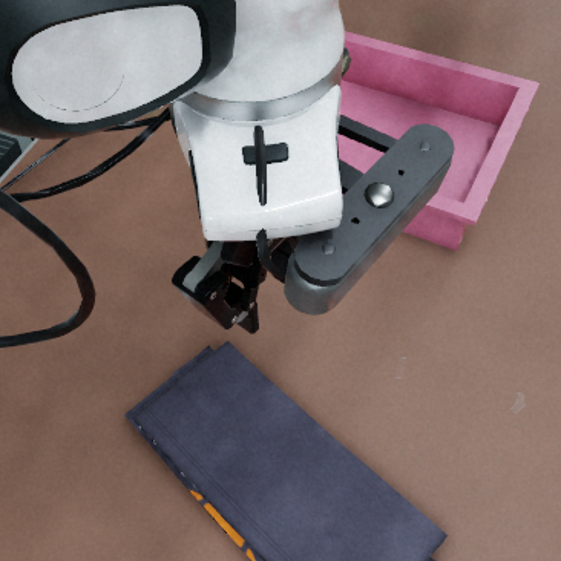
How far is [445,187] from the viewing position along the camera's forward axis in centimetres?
101.4

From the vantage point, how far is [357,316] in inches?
35.20

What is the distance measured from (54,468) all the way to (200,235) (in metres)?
0.350

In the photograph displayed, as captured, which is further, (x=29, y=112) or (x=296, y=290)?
(x=296, y=290)

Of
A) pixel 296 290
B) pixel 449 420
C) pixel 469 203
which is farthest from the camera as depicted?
pixel 469 203

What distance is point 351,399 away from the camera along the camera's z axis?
2.719 feet

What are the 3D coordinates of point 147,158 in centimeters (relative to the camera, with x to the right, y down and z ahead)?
(-19.6, -18.0, 105.9)

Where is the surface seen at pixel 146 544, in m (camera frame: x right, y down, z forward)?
(-0.133, 0.260, 0.734)

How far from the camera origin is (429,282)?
0.924 meters

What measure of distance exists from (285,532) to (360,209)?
0.464m

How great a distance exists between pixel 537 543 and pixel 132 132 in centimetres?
75.9

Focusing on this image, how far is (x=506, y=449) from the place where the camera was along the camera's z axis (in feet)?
2.608

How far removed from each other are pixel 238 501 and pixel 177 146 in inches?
21.49

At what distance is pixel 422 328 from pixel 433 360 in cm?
4.4

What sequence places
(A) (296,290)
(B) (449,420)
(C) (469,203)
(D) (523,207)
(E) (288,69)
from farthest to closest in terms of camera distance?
(D) (523,207)
(C) (469,203)
(B) (449,420)
(A) (296,290)
(E) (288,69)

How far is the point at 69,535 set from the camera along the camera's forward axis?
2.423 feet

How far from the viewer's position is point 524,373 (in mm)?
849

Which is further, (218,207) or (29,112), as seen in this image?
(218,207)

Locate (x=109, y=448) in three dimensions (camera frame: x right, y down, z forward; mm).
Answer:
(-185, 181, 793)

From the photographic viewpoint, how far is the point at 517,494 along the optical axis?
0.767m

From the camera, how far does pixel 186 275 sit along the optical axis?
428mm

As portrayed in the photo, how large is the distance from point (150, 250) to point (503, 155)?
47.0cm

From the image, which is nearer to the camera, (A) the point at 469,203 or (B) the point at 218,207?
(B) the point at 218,207
